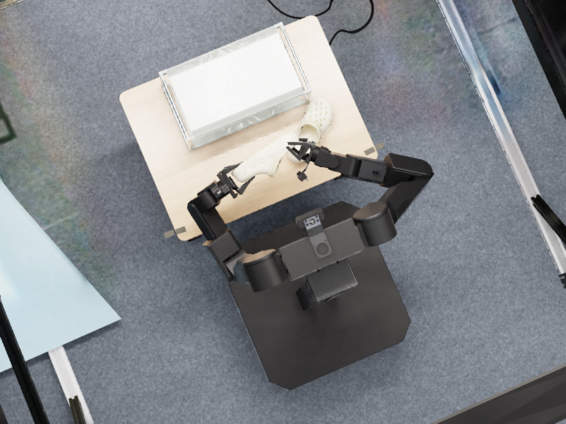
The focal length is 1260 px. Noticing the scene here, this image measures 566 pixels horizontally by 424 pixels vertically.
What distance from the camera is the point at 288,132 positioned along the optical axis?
4351 millimetres

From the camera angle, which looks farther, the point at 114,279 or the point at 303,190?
the point at 114,279

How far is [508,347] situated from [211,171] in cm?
150.4

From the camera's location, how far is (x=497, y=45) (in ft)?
17.60

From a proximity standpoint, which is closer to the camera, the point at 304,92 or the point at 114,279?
the point at 304,92

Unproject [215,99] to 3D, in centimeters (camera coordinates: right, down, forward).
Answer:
(-23.9, -40.1, 445.9)

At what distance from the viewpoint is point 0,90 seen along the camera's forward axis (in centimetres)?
526.0

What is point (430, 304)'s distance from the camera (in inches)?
205.34

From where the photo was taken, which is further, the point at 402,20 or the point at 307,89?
the point at 402,20

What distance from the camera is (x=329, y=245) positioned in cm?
409.5

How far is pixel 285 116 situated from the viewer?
466.1 centimetres

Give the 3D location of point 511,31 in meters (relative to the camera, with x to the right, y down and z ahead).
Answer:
(0.978, -0.773, 5.375)

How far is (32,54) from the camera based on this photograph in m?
5.28

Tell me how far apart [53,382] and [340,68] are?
5.807 feet

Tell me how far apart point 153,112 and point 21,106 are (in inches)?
34.34

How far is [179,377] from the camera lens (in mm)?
5139

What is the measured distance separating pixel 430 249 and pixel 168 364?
1.18 meters
